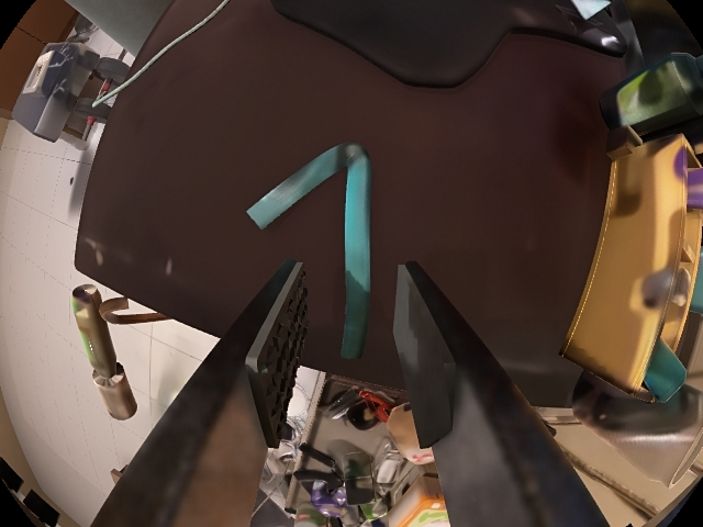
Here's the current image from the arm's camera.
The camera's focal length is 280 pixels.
Need depth of the small yellow desk organiser seen at (645, 265) from the camera.
Answer: 3.5 inches
Is the turquoise strap seen at (353, 231) more than 3 inches from where the picture was taken? Reply YES or NO.
Answer: YES
In terms of distance to the camera, which is greater: the beige green bottle seen at (104, 372) or the pale green cable seen at (186, 35)?
Answer: the beige green bottle
Could you estimate how far the dark green bottle seen at (623, 107) is from the camera?
Answer: 4.0 inches
Between the spot at pixel (369, 256) and the spot at pixel (417, 514), how much farther out is the latter?
Answer: 6.1 inches
Tell me the distance from the camera to the spot at pixel (416, 469).
Answer: 15.8 inches
I'm trying to tell which is farther from the camera, the spot at pixel (91, 318) or the spot at pixel (414, 66).
Answer: the spot at pixel (91, 318)
distance the dark green bottle seen at (623, 107) and the pale green cable seen at (186, 35)
Answer: 11.2 inches
